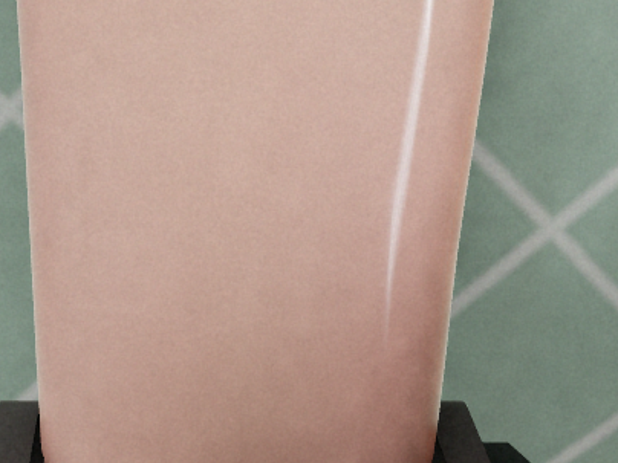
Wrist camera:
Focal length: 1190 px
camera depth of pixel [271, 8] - 107 mm.
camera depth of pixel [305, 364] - 124 mm.
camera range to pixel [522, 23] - 187 mm.
